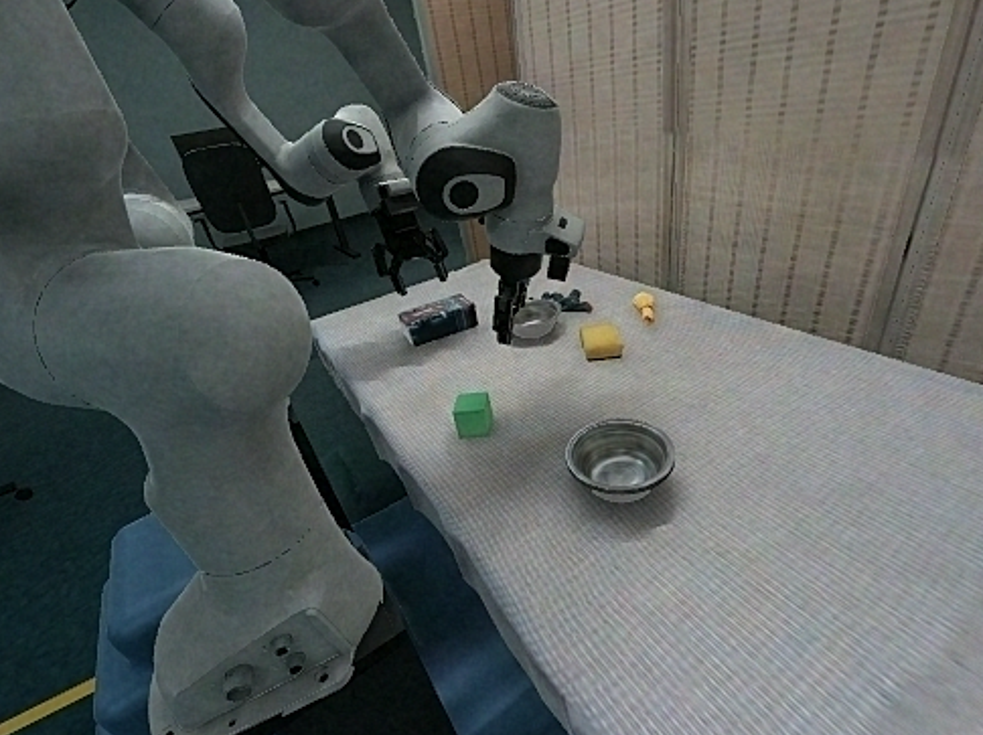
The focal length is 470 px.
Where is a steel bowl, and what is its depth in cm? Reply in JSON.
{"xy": [629, 464], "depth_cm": 62.9}
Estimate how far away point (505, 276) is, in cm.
65.2
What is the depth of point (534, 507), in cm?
60.2
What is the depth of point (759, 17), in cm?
85.2
